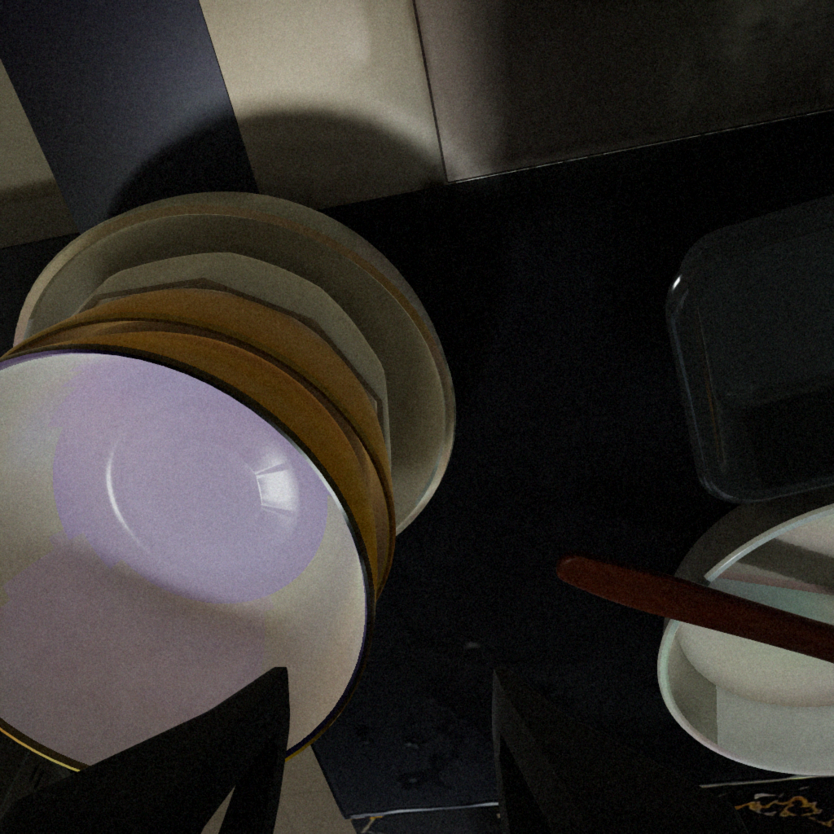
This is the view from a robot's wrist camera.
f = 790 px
**Question:** Looking at the image, how far left or right of the fingertips is the brown wooden spatula located at <723, 618> (centimetres)? A rough figure will do. Positive means right.
**Answer:** +14

**Question:** Are my finger tips less than 10 cm off from the spot at <172, 211>? True or false?
**Answer:** False

**Question:** Sideways adjustment for the spot at <730, 218> (centimetres)? A rough figure will do. Count right as positive.
**Answer:** +13

